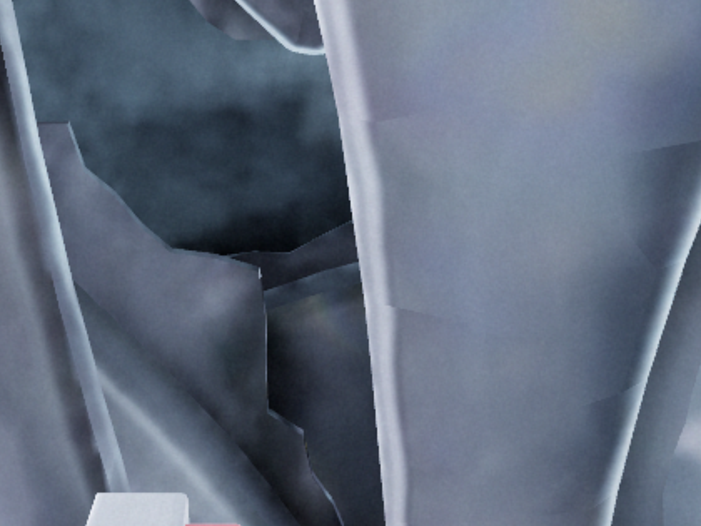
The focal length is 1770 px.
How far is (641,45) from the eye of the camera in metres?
0.11

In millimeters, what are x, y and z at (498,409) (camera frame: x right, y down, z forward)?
(10, 10, 118)

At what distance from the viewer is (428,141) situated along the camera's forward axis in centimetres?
11.0

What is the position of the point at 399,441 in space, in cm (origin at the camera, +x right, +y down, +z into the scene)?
(0.3, 1.2, 11.8)

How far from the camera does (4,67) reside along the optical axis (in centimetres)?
10.7

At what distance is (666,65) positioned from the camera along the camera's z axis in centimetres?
11.0

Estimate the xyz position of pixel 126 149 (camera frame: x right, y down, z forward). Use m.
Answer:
(-0.024, -0.012, 0.186)

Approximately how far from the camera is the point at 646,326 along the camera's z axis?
119mm

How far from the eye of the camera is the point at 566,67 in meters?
0.11

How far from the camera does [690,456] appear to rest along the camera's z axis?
175 mm

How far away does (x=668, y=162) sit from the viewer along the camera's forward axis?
0.11 m

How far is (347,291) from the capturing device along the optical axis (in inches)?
6.52
